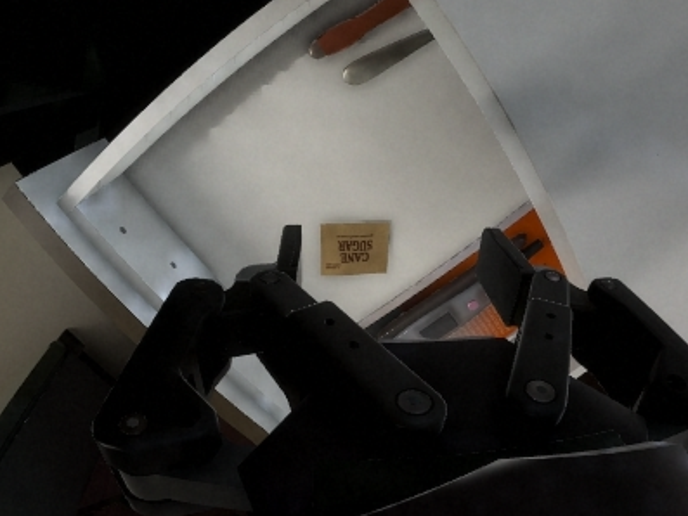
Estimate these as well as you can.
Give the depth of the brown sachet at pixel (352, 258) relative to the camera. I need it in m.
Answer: Close to 0.382 m.
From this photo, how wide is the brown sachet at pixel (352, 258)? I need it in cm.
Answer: 6.0 cm wide.
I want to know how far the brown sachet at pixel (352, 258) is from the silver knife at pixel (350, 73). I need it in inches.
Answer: Estimated: 6.3 in.
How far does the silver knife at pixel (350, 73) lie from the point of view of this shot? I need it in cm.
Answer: Estimated at 32.2 cm.
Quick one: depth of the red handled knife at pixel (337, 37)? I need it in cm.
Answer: It's roughly 30.4 cm from the lens.
